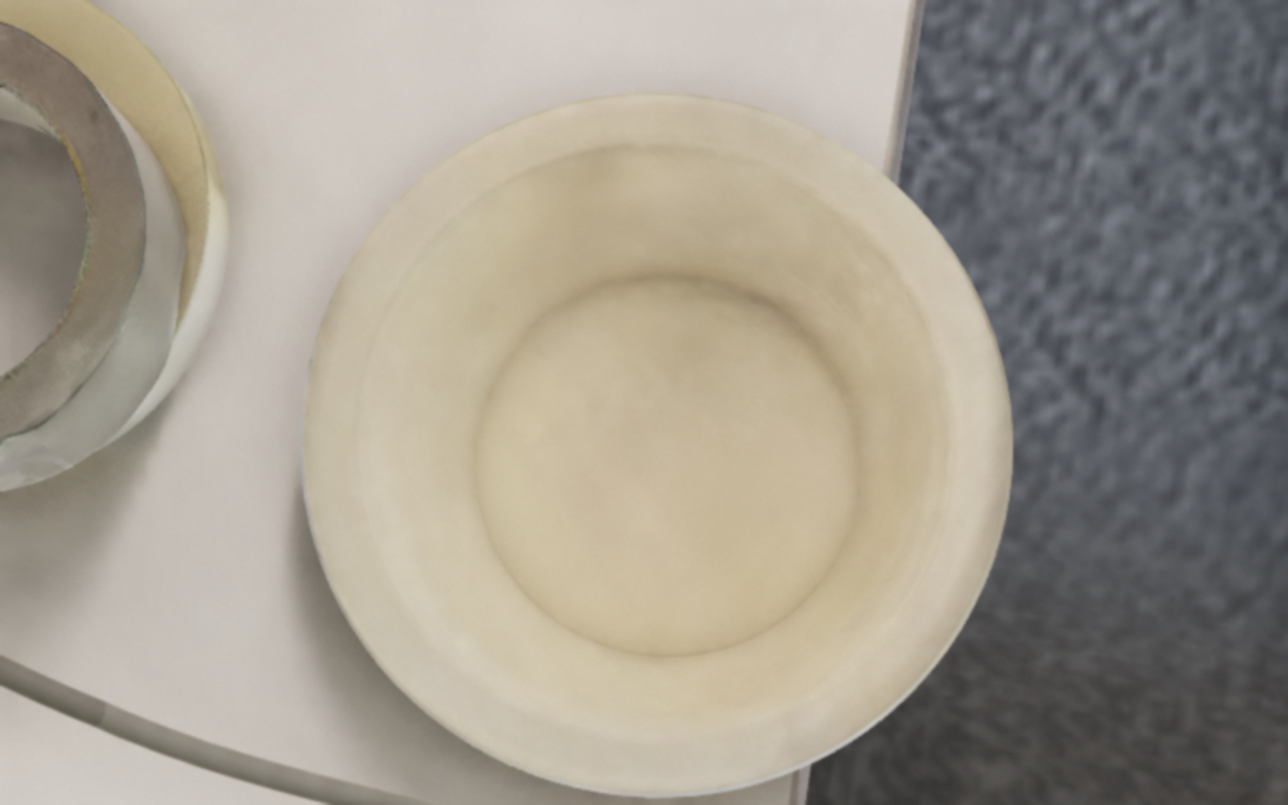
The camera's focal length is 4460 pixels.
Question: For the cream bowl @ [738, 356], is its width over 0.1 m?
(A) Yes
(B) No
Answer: (A) Yes

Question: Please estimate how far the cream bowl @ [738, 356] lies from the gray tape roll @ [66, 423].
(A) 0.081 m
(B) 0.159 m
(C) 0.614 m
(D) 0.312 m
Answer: (B) 0.159 m

